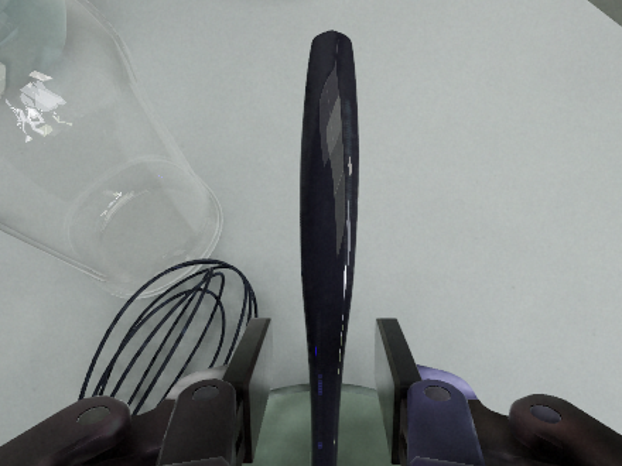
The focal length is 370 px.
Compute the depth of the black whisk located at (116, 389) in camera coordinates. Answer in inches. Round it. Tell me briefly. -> About 6in.
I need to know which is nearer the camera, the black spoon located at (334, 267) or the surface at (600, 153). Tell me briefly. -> The black spoon located at (334, 267), it seems.
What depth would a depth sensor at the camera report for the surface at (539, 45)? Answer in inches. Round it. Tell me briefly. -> Maybe 12in.
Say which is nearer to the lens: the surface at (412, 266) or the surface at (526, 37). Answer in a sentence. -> That's the surface at (412, 266).
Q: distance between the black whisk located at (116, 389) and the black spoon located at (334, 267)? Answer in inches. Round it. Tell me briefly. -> Straight line: 5in.
